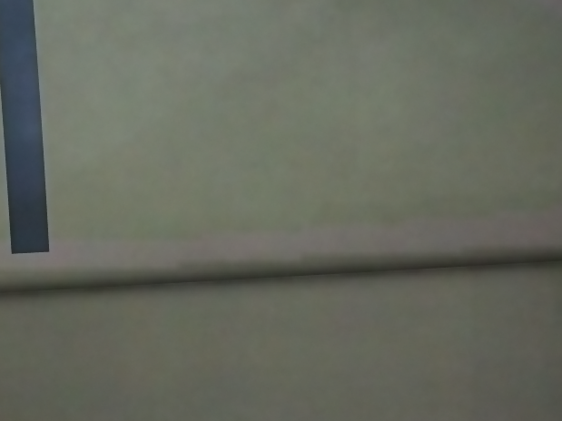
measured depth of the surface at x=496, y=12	49.9 cm
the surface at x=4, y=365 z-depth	50.1 cm
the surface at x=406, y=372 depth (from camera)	49.7 cm
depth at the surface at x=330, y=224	51.4 cm
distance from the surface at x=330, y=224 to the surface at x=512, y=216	2.6 cm
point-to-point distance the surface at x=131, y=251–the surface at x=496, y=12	6.4 cm
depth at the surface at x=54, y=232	51.2 cm
